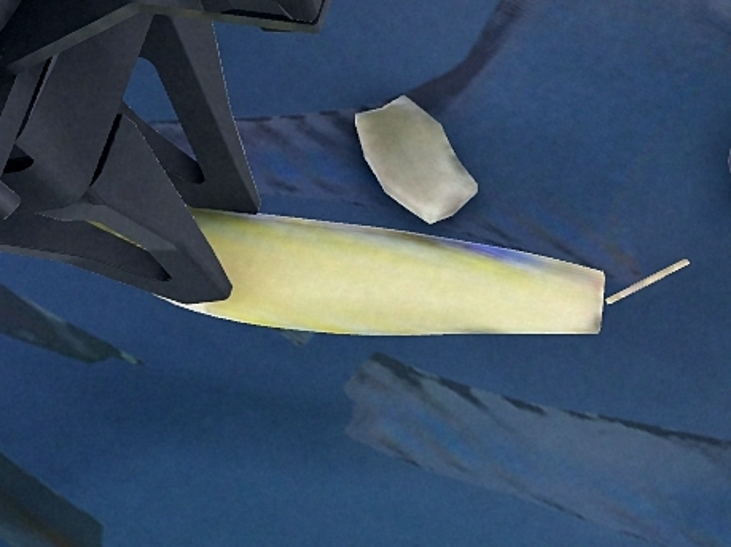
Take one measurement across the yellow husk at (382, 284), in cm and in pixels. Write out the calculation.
Physical span: about 2.5 cm
Endpoints: (376, 335), (389, 229)
Span in the image = sqrt((389 - 376)^2 + (335 - 229)^2) = 107 px
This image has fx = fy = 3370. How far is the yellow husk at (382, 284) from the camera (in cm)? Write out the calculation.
Depth = focal length * physical span / span in the image = 3370 * 2.5 / 107 = 78.7 cm
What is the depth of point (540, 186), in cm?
88.1
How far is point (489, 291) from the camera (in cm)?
76.7
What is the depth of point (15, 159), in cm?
69.5
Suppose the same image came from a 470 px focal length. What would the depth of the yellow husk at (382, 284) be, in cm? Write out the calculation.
Depth = focal length * physical span / span in the image = 470 * 2.5 / 107 = 11.0 cm
